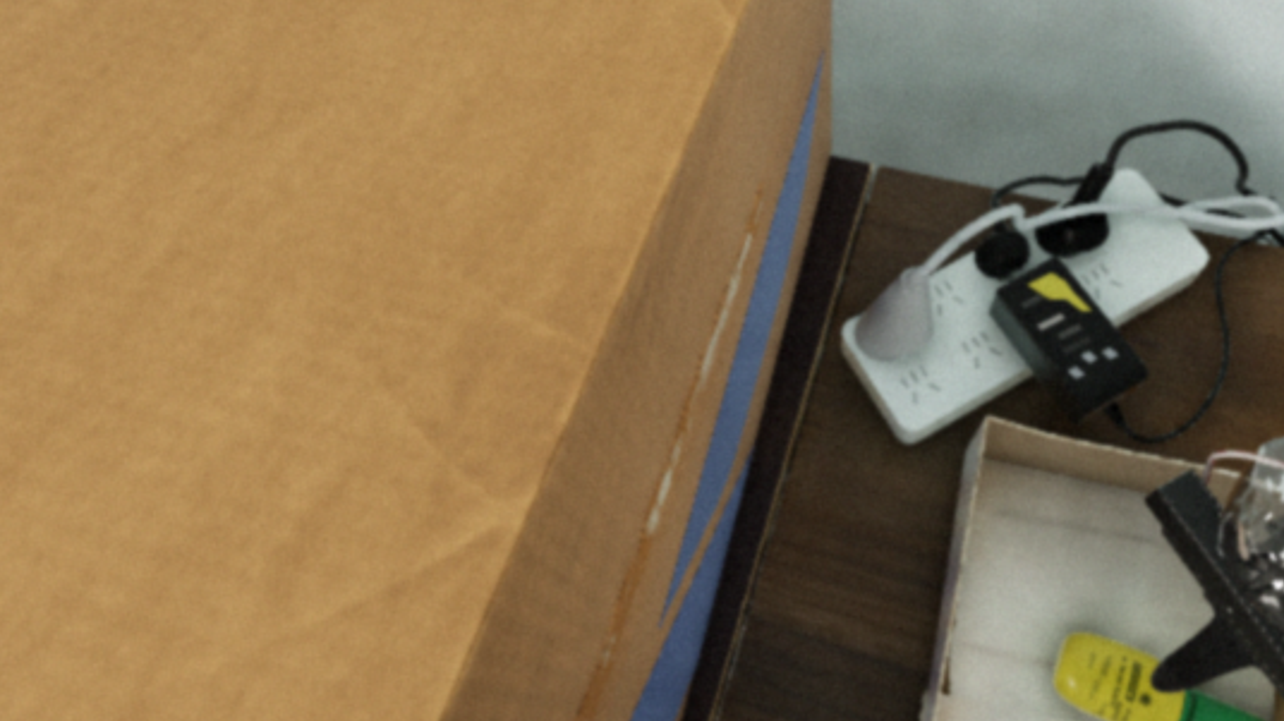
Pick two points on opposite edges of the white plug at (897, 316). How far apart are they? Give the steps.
Physical span ≈ 3.7 cm
Edge pixels: (878, 297), (925, 344)
Span in pixels = √((925 − 878)² + (344 − 297)²) = 66 px
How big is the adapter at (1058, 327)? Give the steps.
Physical span ≈ 9.1 cm
Edge pixels: (1019, 275), (1123, 414)
Span in pixels = √((1123 − 1019)² + (414 − 275)²) = 174 px
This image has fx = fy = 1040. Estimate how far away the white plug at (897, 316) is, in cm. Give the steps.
Depth = focal length × physical span ÷ span in pixels = 1040 × 3.7 ÷ 66 = 58.3 cm
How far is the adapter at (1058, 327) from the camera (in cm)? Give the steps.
Depth = focal length × physical span ÷ span in pixels = 1040 × 9.1 ÷ 174 = 54.4 cm
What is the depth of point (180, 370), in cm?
26.8
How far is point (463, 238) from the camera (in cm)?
29.2
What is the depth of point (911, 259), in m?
0.645
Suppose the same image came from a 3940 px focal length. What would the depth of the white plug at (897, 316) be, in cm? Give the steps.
Depth = focal length × physical span ÷ span in pixels = 3940 × 3.7 ÷ 66 = 220.9 cm
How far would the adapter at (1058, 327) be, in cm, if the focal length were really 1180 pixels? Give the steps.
Depth = focal length × physical span ÷ span in pixels = 1180 × 9.1 ÷ 174 = 61.7 cm
